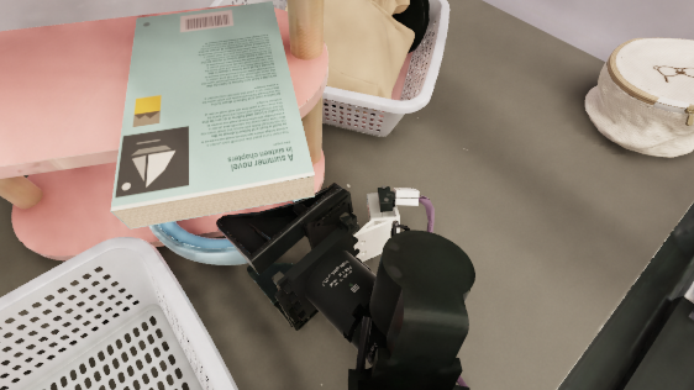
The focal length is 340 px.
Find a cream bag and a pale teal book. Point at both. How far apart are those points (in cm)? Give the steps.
Cream bag: pixel (636, 84), depth ~ 44.7 cm
Pale teal book: pixel (232, 126), depth ~ 23.9 cm
Difference across the image ~ 49.2 cm
Depth difference = 44.7 - 23.9 = 20.8 cm
Straight-line distance = sqrt(difference across the image**2 + depth difference**2) = sqrt(49.2**2 + 20.8**2) = 53.4 cm
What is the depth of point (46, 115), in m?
0.283
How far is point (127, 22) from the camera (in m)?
0.351
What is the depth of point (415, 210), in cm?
44.6
